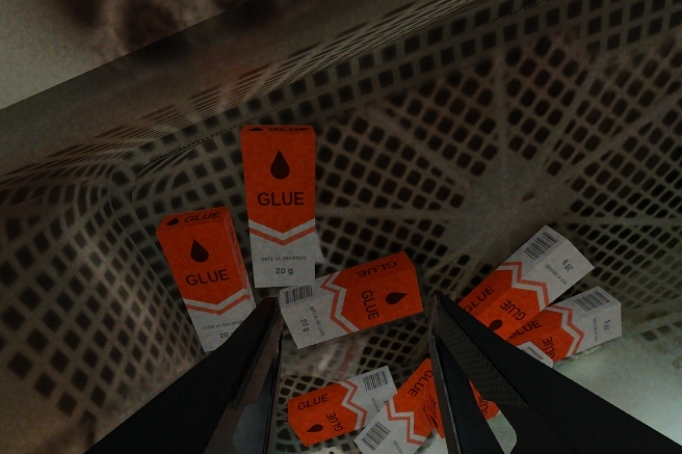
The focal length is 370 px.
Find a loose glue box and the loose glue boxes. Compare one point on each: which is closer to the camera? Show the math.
Loose glue box: pixel (289, 183), depth ≈ 19.8 cm
Loose glue boxes: pixel (499, 304), depth ≈ 26.2 cm
Depths: 19.8 < 26.2
Answer: loose glue box
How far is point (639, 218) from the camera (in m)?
0.266
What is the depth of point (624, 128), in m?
0.229
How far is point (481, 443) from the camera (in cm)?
10.4
